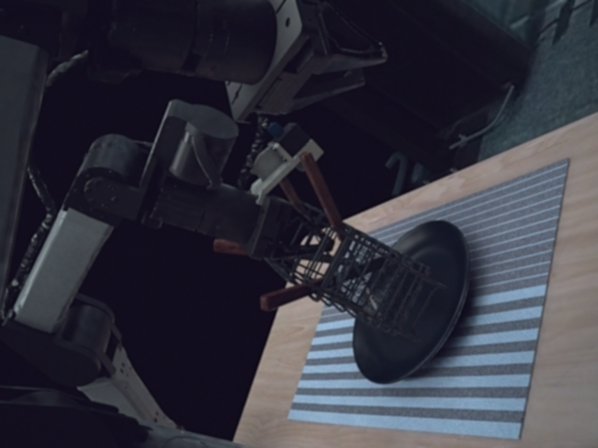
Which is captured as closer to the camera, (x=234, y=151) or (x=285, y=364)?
(x=285, y=364)

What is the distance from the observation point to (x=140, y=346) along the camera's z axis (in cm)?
196.3

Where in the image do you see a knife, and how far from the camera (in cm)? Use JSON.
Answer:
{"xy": [306, 160], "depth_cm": 64.2}

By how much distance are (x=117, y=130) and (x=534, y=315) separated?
160.2cm

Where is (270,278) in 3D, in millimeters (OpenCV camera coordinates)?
(-93, 178, 2162)

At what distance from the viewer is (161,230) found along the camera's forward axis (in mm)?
2036

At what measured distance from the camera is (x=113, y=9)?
370 mm

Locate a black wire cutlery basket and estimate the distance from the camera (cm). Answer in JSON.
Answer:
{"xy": [367, 317], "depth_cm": 70.9}

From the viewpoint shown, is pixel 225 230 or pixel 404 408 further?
pixel 404 408

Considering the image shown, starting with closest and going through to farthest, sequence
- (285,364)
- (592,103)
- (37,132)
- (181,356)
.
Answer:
(285,364) < (592,103) < (37,132) < (181,356)

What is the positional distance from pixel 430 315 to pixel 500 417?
0.561ft

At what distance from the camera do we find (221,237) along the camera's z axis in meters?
0.703

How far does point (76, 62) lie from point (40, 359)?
349 millimetres

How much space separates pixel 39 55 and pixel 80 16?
0.107 ft

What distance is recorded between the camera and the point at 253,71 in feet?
1.401

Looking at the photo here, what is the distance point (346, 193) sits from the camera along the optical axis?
2261 millimetres

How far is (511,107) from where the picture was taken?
2.105m

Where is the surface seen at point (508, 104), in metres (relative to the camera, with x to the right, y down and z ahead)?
(0.674, -0.386, 2.129)

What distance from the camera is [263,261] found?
2148mm
